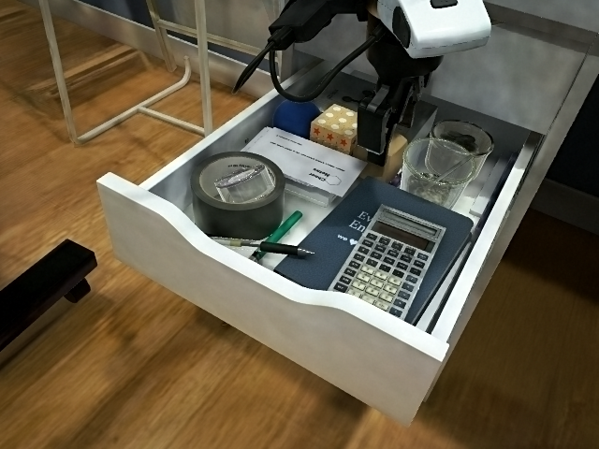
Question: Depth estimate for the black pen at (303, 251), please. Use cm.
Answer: Close to 47.3cm.

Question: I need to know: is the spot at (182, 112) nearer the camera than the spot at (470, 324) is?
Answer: no

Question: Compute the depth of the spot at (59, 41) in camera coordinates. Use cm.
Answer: It's about 190.9cm away.

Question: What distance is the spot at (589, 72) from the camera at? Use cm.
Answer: The depth is 49.1cm.

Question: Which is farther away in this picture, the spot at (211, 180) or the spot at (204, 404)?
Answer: The farther one is the spot at (204, 404).

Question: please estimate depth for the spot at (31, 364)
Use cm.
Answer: Looks like 94.5cm.

